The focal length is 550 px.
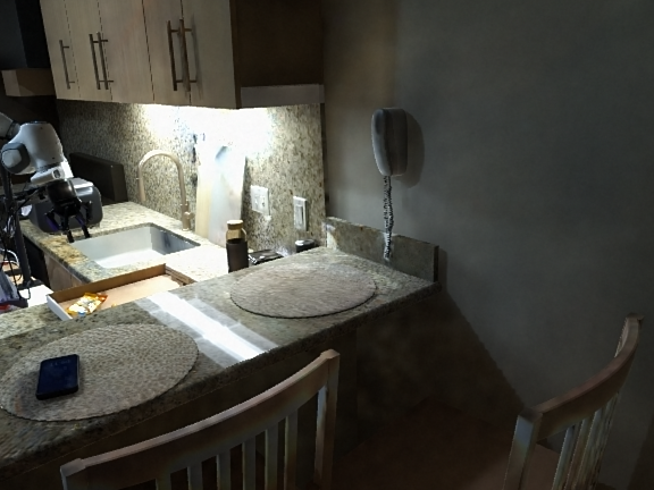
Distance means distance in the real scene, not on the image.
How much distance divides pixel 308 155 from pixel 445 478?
105.3 cm

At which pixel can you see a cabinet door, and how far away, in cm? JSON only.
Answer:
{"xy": [214, 79], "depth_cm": 157.4}

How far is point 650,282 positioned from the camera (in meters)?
1.098

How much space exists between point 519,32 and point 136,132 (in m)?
2.181

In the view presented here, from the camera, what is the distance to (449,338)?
154.1 centimetres

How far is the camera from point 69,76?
2.546m

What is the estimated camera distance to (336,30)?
1.610m

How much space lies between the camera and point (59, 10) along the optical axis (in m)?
2.452

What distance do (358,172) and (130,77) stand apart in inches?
38.54

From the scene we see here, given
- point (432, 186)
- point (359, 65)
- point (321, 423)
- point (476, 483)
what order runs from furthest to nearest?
1. point (359, 65)
2. point (432, 186)
3. point (476, 483)
4. point (321, 423)

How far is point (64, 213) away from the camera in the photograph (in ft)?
5.192

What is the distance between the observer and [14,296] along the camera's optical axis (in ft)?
6.333

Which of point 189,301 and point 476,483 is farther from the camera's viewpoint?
point 189,301

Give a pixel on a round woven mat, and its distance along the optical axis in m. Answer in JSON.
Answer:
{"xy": [145, 353], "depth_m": 1.167}

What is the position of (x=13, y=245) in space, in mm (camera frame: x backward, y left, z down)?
(-2799, 1607, 3)

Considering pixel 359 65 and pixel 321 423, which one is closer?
pixel 321 423

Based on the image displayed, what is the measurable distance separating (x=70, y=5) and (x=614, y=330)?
93.79 inches

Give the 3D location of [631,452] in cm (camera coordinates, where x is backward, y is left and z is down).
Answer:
(-120.5, -66.9, 45.5)

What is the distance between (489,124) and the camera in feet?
4.242

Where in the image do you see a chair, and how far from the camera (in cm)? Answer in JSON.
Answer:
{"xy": [148, 488], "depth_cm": 121.3}
